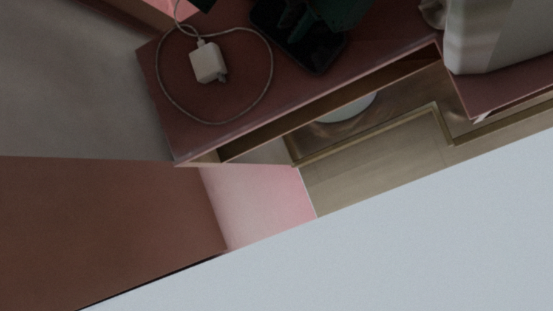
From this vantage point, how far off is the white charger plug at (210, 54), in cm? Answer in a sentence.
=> Seen from the camera, the white charger plug at (210, 54) lies at a depth of 71.7 cm.
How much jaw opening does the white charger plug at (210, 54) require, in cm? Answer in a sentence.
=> The width of the white charger plug at (210, 54) is 5.3 cm.
